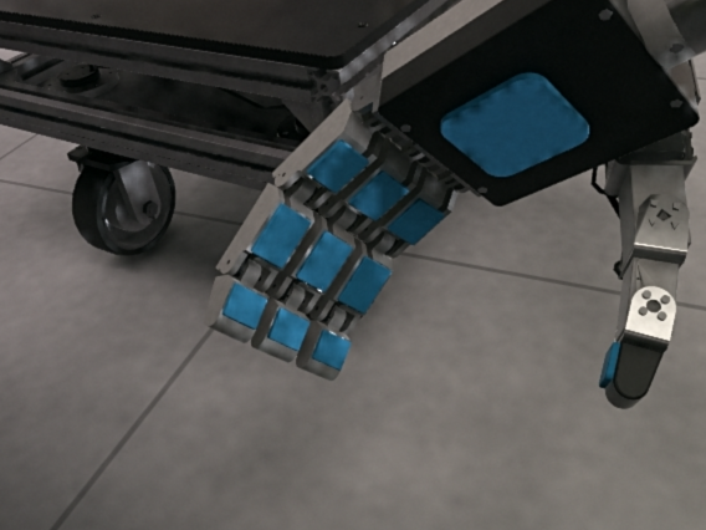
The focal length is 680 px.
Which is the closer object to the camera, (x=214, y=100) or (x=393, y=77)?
(x=393, y=77)

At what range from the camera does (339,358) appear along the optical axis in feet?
1.343

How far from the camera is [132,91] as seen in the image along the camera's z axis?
77.0 cm

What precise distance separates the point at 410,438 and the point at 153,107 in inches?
17.25

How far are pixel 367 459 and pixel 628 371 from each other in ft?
1.259

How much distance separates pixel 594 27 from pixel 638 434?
473 millimetres

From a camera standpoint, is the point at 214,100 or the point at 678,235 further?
the point at 214,100

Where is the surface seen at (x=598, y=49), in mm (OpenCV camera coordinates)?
(101, -89, 276)

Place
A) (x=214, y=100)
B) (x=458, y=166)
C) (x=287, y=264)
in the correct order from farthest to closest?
(x=214, y=100), (x=287, y=264), (x=458, y=166)

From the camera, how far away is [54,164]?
1.155 m

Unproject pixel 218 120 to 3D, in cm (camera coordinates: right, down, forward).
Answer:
(-13.7, -14.8, 69.3)

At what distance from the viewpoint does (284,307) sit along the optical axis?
1.269 ft

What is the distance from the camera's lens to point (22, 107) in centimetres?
71.5

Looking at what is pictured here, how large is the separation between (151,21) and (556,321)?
1.677 ft

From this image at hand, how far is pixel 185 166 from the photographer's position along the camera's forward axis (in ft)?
2.075

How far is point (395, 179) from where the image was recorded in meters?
0.375

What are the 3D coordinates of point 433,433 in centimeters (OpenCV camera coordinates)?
(7.8, 16.2, 65.5)

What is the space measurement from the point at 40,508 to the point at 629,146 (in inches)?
23.55

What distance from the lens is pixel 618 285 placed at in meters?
0.786

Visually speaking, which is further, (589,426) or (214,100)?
(214,100)

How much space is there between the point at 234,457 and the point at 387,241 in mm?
345

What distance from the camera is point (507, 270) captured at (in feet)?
2.712

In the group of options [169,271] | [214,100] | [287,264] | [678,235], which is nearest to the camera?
[678,235]
